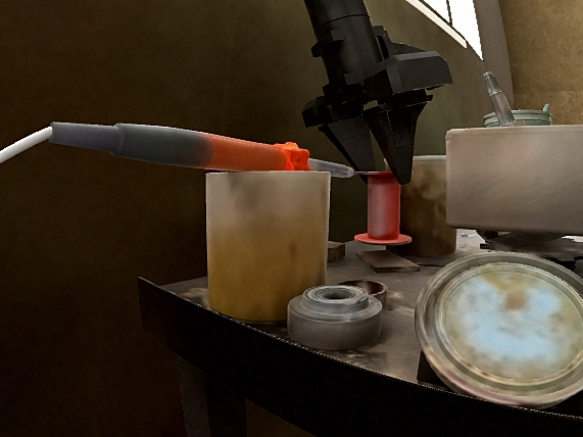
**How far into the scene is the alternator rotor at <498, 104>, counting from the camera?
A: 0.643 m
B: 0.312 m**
B

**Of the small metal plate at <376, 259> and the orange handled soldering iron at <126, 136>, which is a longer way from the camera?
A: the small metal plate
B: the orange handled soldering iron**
A

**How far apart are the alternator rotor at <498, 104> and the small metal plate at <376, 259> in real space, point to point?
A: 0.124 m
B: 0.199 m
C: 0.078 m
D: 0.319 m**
B

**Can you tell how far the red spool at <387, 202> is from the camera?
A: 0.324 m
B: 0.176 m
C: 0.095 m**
A

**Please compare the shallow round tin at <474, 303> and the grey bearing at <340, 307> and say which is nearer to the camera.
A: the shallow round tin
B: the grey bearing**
A

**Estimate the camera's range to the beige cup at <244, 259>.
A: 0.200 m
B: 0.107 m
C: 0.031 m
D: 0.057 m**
A

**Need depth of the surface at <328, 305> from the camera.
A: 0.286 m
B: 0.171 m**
B

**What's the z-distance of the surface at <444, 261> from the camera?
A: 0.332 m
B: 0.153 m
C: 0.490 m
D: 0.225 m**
A

